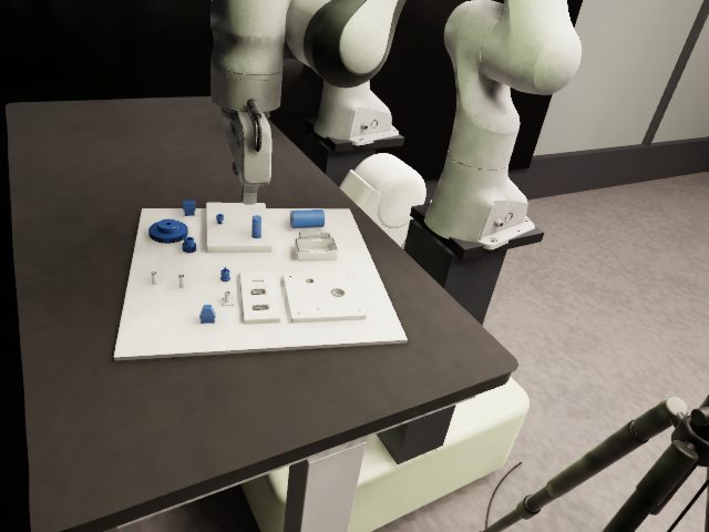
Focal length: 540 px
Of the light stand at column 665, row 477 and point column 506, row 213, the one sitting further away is point column 506, row 213.
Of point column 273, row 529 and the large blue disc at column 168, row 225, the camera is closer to the large blue disc at column 168, row 225.
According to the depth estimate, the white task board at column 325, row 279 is 848 millimetres from the camera.
